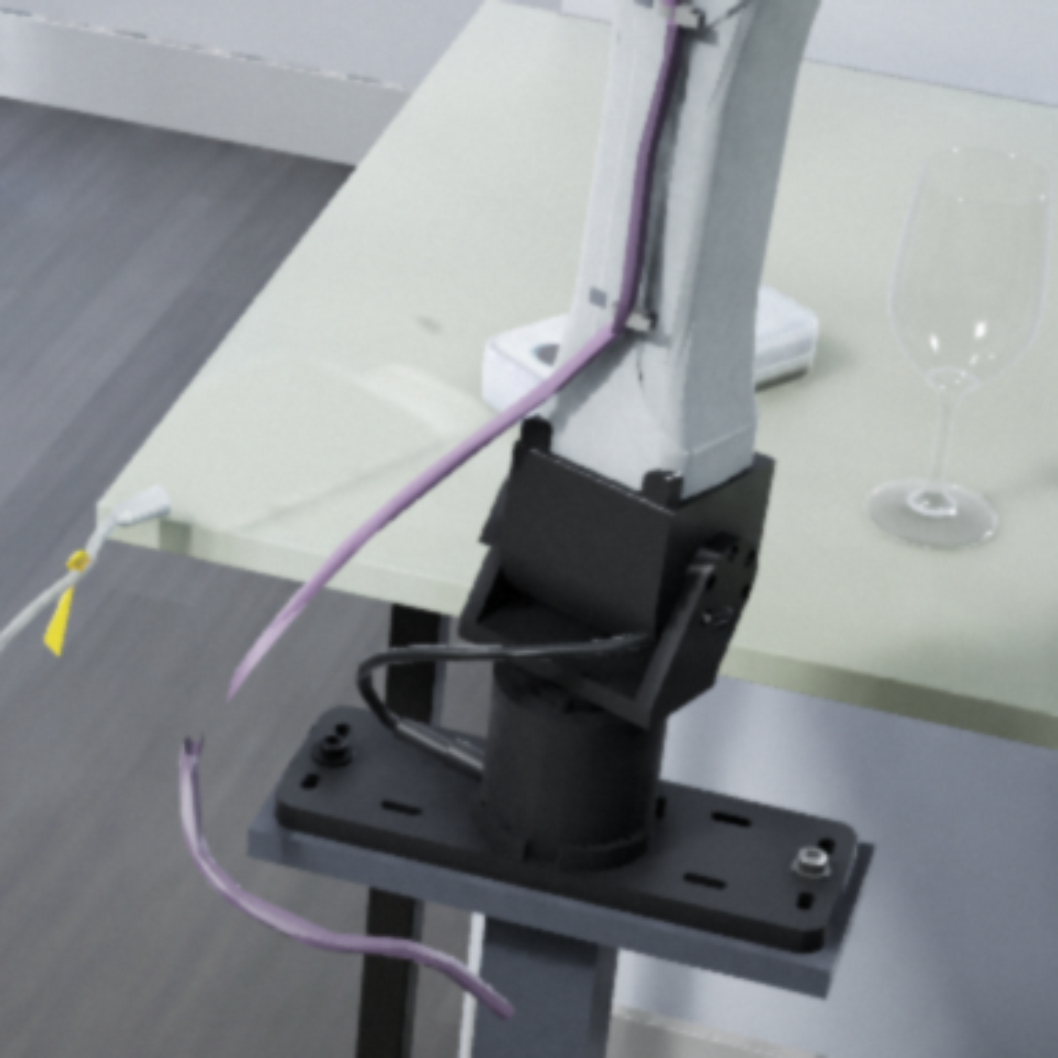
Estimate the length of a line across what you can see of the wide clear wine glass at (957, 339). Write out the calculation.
True size ≈ 16.5 cm
Endpoints: (916, 545), (996, 148)
Size in the image = √((996 - 916)² + (545 - 148)²) = 405 px
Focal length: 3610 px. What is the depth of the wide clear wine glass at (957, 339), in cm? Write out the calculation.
Distance from the camera = focal length × true size / size in the image = 3610 × 16.5 / 405 = 147.1 cm
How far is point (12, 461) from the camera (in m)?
2.981
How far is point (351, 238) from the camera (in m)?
1.692
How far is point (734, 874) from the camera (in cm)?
125.1
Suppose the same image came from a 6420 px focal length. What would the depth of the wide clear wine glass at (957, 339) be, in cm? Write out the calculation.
Distance from the camera = focal length × true size / size in the image = 6420 × 16.5 / 405 = 261.6 cm
